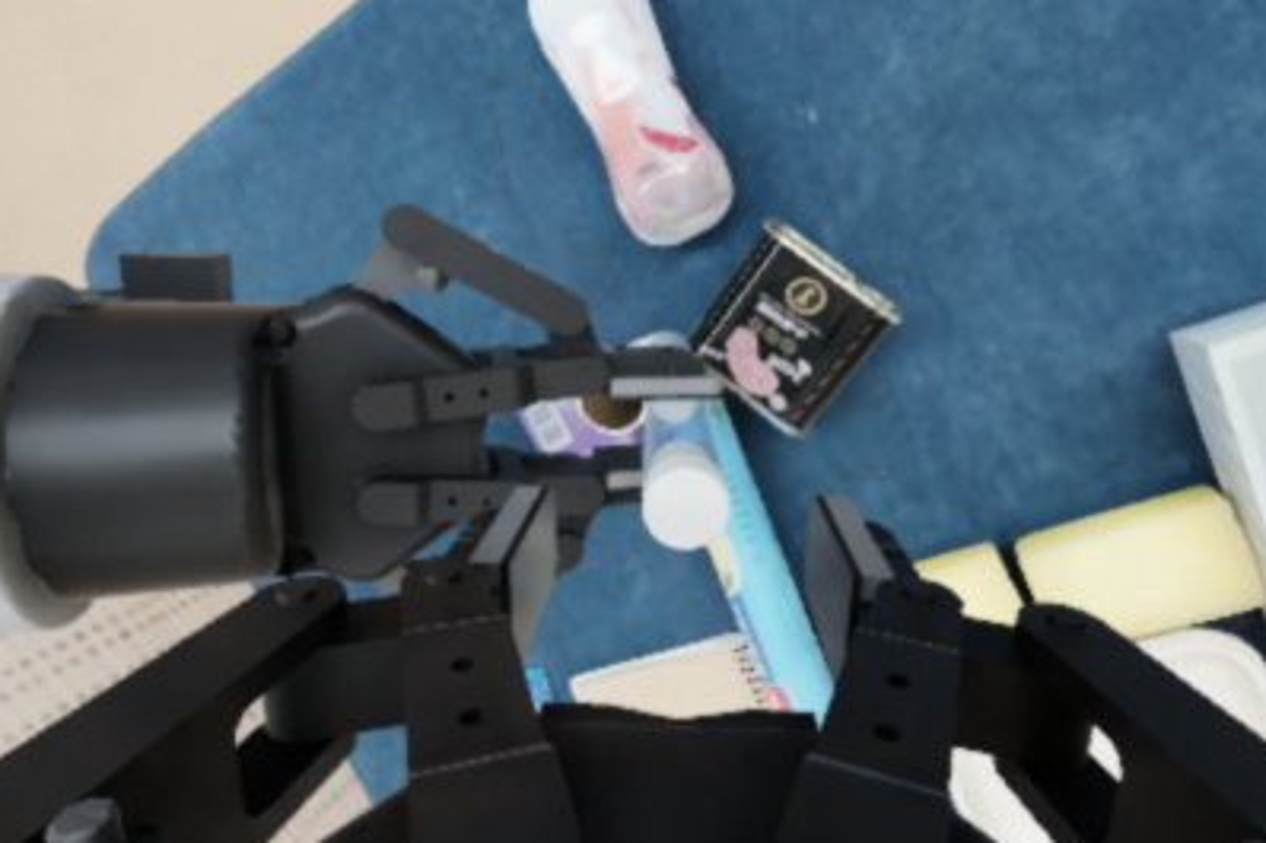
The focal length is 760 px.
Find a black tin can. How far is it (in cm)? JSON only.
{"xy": [790, 329], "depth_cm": 43.8}
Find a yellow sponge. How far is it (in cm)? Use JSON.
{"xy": [1153, 571], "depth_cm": 42.2}
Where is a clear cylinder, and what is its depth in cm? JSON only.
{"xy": [682, 434], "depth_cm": 19.7}
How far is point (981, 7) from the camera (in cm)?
41.5
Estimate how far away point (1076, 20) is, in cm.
40.3
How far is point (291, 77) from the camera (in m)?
0.558
